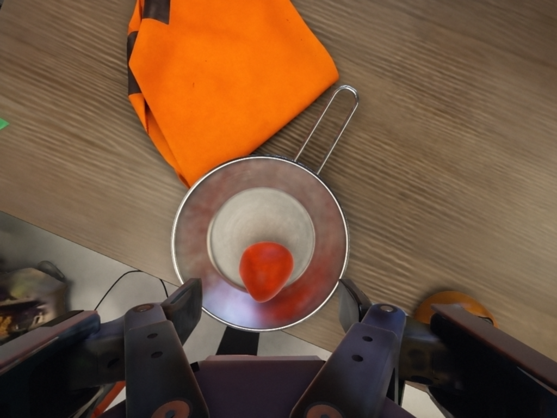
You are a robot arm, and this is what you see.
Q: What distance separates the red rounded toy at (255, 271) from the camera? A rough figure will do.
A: 0.17 m.
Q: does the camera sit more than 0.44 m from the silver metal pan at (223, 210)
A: No.
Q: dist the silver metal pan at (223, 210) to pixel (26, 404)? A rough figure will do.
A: 0.16 m.
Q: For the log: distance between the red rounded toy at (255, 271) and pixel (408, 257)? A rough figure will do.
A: 0.13 m.
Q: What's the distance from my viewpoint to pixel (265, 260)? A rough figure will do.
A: 0.17 m.
